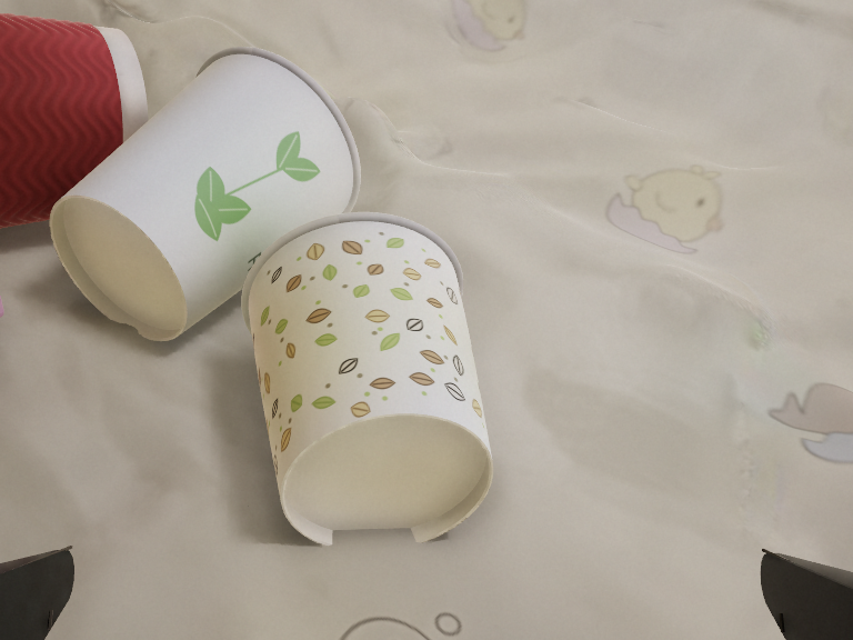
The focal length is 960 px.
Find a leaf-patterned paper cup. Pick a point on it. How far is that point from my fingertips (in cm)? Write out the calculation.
Where the fingertips would meet: at (415, 539), depth ≈ 15.9 cm
Leaf-patterned paper cup: at (372, 392), depth ≈ 22.9 cm
Forward = object depth - fingertip depth = 22.9 - 15.9 = 7.0 cm
Right of the fingertips ≈ -1.1 cm
Down from the fingertips ≈ -1.9 cm
Straight-line distance = √(forward² + right² + down²) = √(7.0² + (-1.1)² + (-1.9)²) = 7.3 cm
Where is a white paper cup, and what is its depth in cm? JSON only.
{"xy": [199, 233], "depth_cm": 28.1}
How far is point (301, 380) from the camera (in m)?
0.24
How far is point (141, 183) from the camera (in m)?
0.28
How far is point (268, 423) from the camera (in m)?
0.25
